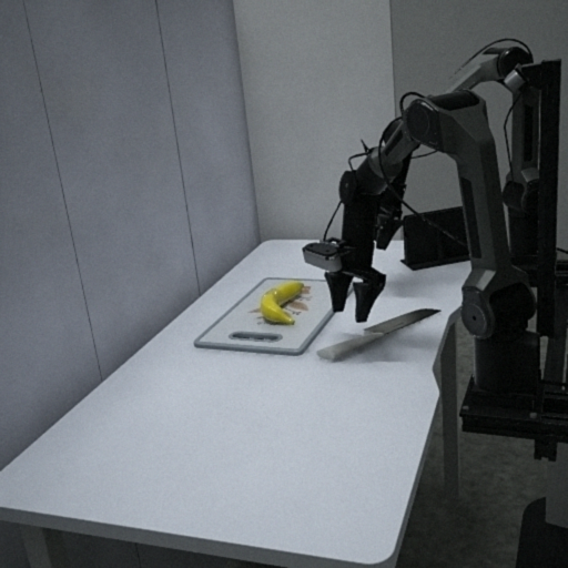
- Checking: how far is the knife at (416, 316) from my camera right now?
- Close to 1.46 metres.
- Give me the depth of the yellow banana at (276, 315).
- It's roughly 1.46 metres from the lens.
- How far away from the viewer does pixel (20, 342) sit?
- The depth is 1.16 metres.
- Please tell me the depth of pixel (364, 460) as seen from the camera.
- It's about 1.02 metres away.
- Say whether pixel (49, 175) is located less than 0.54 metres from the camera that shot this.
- no
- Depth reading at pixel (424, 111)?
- Roughly 1.01 metres from the viewpoint.
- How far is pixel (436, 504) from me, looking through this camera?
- Looks like 2.08 metres.
